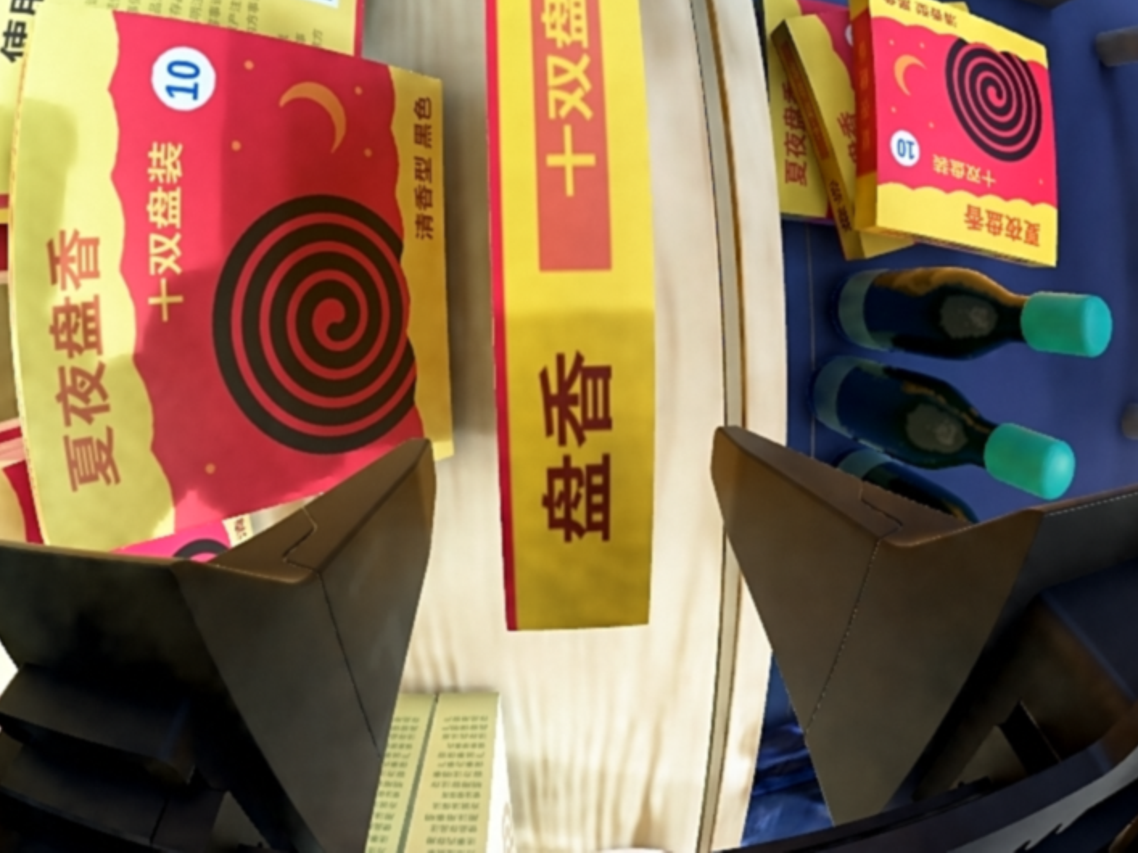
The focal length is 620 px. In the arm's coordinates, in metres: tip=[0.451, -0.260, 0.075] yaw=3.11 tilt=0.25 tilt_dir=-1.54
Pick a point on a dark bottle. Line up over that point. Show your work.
Dark bottle: at (982, 313)
Going straight down, the gripper lands at: (557, 381)
Error right in the picture ≈ 0.170 m
Error up in the picture ≈ 0.024 m
Picture right, in the arm's axes = (cos(yaw), sin(yaw)) = (cos(3.11), sin(3.11)) = (-1.000, 0.032)
Picture up, in the arm's axes = (-sin(yaw), cos(yaw)) = (-0.032, -1.000)
Move = error right × picture right + error up × picture up = 0.170 × (-1.000, 0.032) + 0.024 × (-0.032, -1.000) = (-0.171, -0.019) m
Target = tip + move = (0.451, -0.260) + (-0.171, -0.019) = (0.280, -0.279) m
Distance to move = √((-0.171)² + (-0.019)²) = 0.172 m
Lined up before the move (within 0.02 m)? 0.172 ≥ 0.02, so no
